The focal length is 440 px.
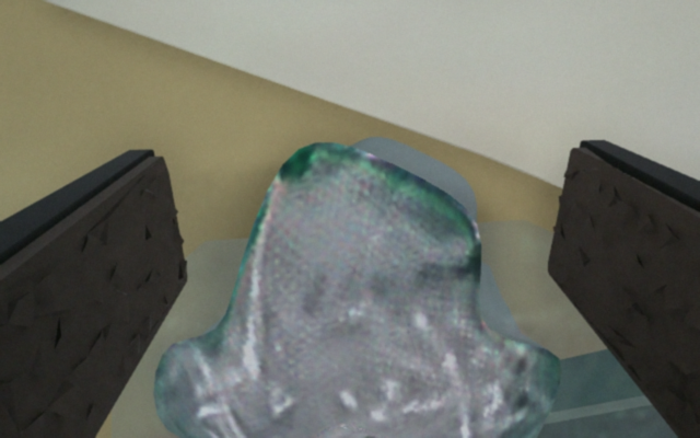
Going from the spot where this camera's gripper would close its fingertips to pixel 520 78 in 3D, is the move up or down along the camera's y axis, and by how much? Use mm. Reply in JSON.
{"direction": "up", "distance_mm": 28}

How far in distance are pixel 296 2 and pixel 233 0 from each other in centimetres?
1.3

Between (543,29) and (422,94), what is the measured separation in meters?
0.028

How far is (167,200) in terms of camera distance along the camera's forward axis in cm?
7.5

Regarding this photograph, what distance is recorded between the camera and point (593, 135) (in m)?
0.089

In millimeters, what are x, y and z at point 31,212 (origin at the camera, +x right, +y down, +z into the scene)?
(-37, -1, 51)

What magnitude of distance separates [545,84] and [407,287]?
50mm

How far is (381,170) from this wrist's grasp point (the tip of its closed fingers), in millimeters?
11

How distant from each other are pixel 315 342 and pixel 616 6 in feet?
0.290

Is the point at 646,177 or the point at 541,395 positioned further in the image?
the point at 541,395

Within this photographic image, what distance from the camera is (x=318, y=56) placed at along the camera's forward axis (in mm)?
90

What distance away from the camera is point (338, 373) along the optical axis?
78 mm

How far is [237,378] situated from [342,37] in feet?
0.228

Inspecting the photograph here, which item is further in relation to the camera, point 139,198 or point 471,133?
point 471,133

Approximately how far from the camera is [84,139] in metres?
0.095

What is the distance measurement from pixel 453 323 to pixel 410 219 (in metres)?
0.021

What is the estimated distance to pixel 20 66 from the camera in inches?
3.71

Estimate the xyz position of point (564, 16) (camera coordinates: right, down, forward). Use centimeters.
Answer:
(4.3, -4.1, 8.9)

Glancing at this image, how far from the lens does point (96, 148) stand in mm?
95

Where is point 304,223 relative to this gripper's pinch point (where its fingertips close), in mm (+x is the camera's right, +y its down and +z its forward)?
(-12, 1, 1)

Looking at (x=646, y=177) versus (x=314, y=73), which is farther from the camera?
(x=314, y=73)

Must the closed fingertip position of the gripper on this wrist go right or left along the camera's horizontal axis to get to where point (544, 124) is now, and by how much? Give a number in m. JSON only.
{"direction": "right", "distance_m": 0.036}

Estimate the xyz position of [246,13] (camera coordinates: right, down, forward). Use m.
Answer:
(-0.021, -0.041, 0.090)

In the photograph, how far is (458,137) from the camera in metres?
0.089

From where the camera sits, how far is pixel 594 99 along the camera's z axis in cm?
8.9
